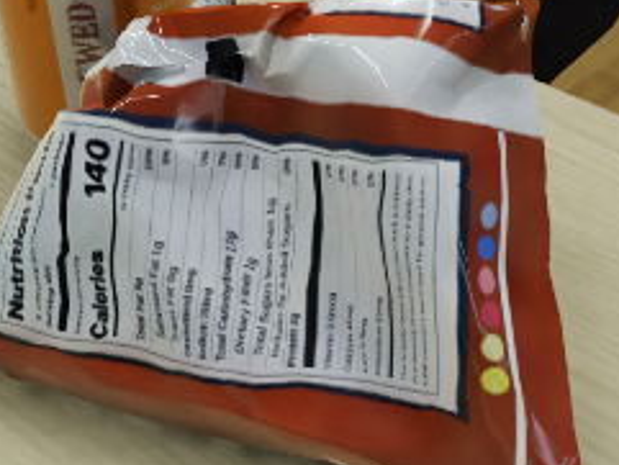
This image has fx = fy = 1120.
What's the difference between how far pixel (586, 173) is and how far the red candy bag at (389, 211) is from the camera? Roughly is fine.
11 cm.

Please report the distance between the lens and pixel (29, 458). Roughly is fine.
25 cm.

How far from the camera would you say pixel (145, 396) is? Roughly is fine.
24 cm.

